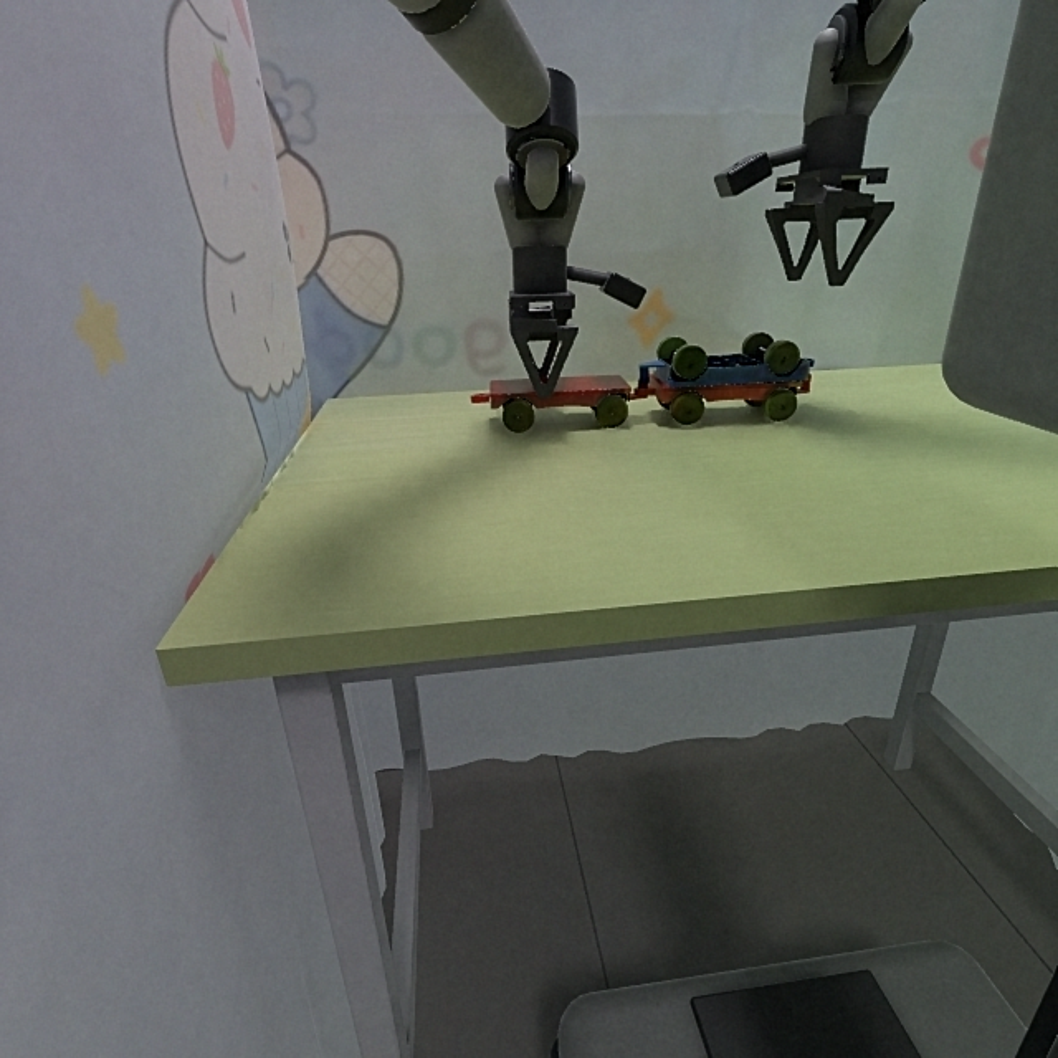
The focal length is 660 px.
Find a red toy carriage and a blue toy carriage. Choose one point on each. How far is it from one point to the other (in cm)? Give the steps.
Red toy carriage: pixel (615, 395), depth ~ 70.5 cm
Blue toy carriage: pixel (744, 367), depth ~ 69.3 cm
Offset in the image plane ~ 13.7 cm
Depth offset = 70.5 - 69.3 = 1.2 cm
Straight-line distance = sqrt(offset in the image plane**2 + depth offset**2) = sqrt(13.7**2 + 1.2**2) = 13.8 cm
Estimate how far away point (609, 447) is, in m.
0.659
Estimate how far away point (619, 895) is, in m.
1.017
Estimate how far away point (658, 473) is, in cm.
58.3
